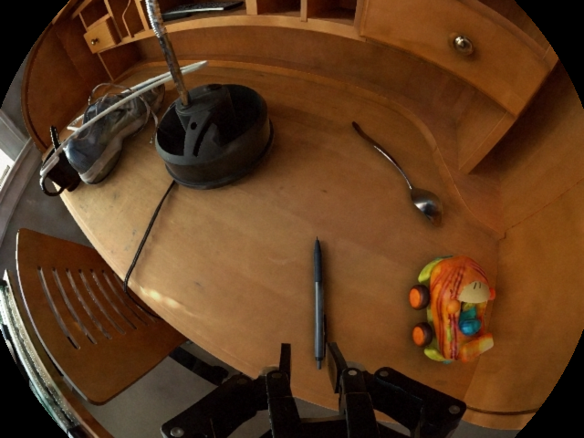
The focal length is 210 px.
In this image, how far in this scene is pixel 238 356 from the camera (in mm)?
186

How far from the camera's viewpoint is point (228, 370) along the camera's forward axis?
75.2cm

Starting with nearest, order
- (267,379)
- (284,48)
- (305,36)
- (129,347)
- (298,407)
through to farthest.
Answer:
(267,379) → (129,347) → (305,36) → (284,48) → (298,407)

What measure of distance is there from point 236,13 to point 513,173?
512mm

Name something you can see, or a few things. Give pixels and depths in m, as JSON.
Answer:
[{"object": "white clothes hanger", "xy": [71, 136], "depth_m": 0.195}, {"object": "desk lamp", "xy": [226, 118], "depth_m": 0.239}, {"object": "orange toy car", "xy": [451, 281], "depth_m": 0.161}, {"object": "pen", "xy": [318, 286], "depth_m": 0.207}, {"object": "wooden chair", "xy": [112, 369], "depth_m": 0.187}]

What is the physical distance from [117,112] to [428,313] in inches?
21.22

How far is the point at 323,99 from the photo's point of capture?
339 mm

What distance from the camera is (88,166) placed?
23.8 cm

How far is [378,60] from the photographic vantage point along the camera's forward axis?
11.51 inches

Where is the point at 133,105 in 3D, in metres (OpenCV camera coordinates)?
(-0.294, -0.211, 0.283)

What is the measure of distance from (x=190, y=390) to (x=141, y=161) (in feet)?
3.299

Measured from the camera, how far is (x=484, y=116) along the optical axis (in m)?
0.196

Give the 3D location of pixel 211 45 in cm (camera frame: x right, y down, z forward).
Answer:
(-20.3, -43.7, 38.9)

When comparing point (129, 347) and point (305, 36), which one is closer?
point (129, 347)

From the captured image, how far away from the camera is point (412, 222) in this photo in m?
0.245

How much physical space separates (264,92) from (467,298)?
1.410 feet

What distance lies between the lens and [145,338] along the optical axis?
31.2cm

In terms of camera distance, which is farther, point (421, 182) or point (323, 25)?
point (421, 182)
